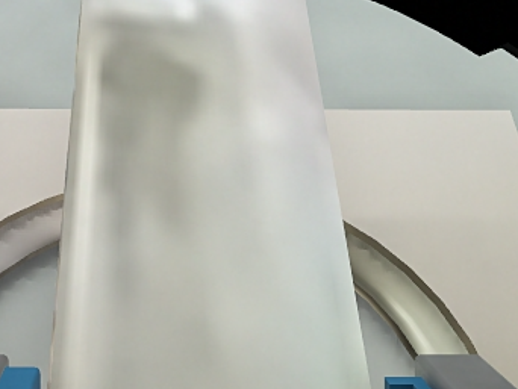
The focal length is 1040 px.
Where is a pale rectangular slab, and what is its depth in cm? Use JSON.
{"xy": [184, 103], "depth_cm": 12.7}
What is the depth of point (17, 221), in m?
0.17
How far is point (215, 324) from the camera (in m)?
0.10
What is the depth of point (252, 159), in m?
0.12
